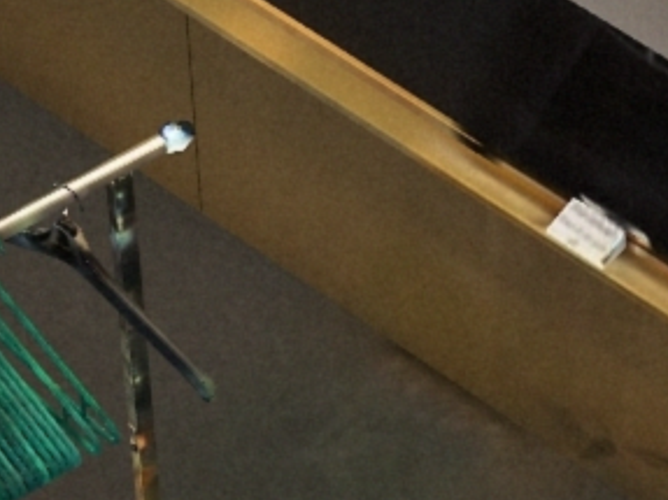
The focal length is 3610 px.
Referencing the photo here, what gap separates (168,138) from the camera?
415.6 cm

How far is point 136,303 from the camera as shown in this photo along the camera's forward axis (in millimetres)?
4209

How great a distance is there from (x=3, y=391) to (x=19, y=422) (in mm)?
40

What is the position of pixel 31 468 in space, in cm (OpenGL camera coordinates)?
(-34.5, -25.0, -411.5)

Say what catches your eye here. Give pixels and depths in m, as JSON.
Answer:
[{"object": "green hanger", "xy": [68, 410], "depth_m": 4.144}, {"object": "black hanger", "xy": [52, 240], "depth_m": 4.222}]

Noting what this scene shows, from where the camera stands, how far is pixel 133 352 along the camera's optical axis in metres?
4.451

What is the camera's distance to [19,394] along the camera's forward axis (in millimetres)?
4137

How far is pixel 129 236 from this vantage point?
13.939 ft

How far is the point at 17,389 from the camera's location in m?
4.138

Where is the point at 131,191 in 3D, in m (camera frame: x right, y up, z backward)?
(-0.235, 0.067, -4.182)

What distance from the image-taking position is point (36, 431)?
412.9 centimetres

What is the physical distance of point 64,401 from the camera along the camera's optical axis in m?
4.145
